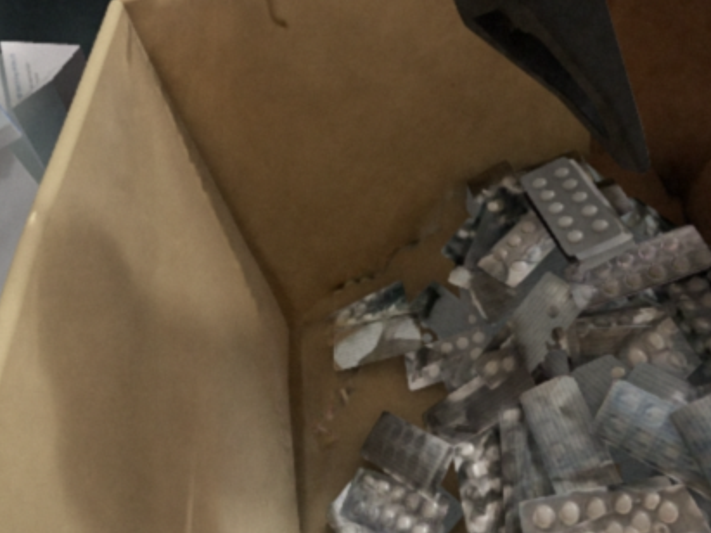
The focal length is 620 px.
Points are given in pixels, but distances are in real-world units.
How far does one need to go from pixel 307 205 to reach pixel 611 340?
233mm

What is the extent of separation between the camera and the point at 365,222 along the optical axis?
0.487m

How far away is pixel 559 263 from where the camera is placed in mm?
403

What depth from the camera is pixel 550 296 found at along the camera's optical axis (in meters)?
0.384

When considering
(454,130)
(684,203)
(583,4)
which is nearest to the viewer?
(583,4)

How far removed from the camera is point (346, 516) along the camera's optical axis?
1.379 ft

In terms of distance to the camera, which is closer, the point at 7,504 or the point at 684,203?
the point at 7,504

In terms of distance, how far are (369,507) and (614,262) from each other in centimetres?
22.1

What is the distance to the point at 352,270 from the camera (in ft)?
1.722

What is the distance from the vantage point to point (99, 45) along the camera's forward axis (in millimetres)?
311

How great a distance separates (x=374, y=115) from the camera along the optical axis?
0.414 m

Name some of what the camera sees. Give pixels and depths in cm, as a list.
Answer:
- blister pack (525, 243): 40.4 cm

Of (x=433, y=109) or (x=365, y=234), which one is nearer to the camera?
(x=433, y=109)

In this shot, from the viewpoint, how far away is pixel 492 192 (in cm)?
44.3

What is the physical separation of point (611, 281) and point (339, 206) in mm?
204

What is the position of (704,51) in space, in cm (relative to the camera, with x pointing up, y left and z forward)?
(11.7, -18.9, 32.4)

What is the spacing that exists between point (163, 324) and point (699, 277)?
0.944 feet

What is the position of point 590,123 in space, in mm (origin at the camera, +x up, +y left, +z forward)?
(48, -78, 202)
